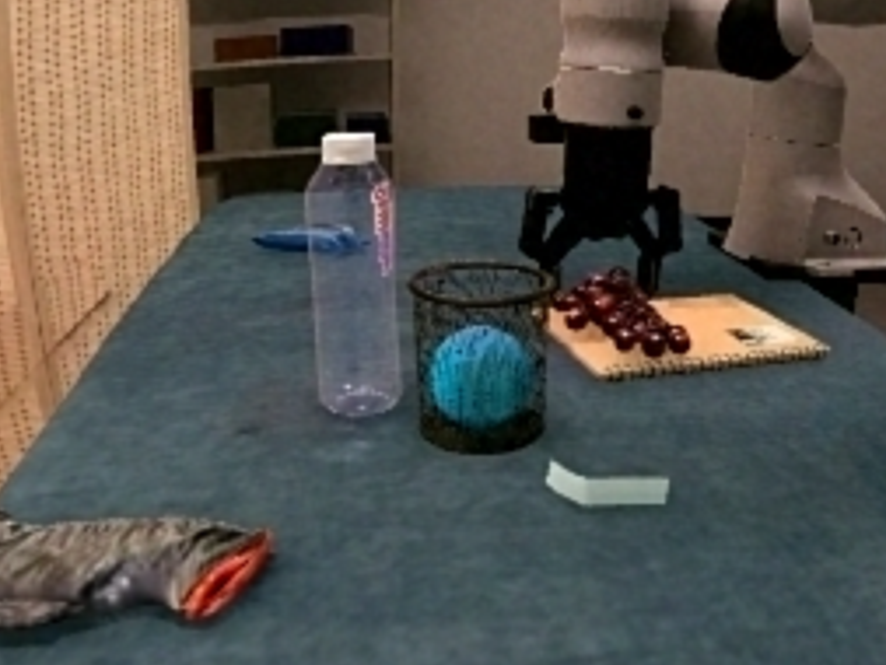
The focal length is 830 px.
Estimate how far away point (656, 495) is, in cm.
44.1
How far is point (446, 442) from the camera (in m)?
0.496
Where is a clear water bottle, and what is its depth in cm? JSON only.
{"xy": [372, 365], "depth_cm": 51.3}
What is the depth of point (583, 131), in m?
0.645
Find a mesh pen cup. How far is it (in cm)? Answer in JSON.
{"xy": [502, 439], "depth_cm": 48.5}
